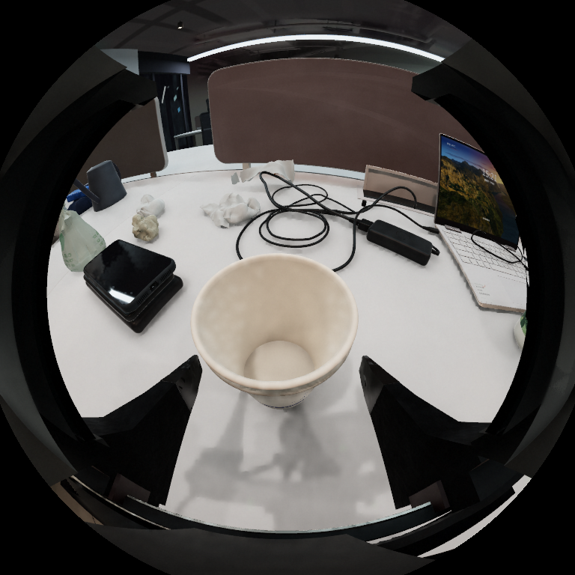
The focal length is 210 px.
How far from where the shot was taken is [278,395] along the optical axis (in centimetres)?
7.5

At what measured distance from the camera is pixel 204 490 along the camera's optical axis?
95mm

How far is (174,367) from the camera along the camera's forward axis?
166 mm

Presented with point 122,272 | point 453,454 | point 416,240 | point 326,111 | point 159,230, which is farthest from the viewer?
point 326,111

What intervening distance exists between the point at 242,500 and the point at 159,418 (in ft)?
0.33

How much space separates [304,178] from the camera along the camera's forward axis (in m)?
0.52

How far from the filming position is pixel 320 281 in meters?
0.12

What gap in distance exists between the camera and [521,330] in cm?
15.3

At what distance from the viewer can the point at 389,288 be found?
234 millimetres

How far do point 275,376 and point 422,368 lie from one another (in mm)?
135

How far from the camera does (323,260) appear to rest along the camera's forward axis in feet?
0.88

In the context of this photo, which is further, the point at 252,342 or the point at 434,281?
the point at 434,281

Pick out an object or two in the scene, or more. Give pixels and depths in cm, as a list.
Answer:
- black phone [123, 282]: 18.8 cm
- tissue ball [229, 213]: 32.6 cm
- dark grey container [111, 189]: 47.6 cm
- black power adapter cord [323, 231]: 29.2 cm
- paper cup [300, 308]: 14.2 cm
- crumpled brown paper [145, 233]: 30.3 cm

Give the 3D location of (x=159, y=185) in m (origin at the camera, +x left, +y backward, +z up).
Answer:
(0.430, -0.574, 0.344)

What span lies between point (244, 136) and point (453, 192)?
0.57 m

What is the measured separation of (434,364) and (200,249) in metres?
0.32

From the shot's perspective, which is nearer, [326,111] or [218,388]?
[218,388]

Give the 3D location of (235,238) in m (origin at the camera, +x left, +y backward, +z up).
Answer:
(0.078, -0.308, 0.073)
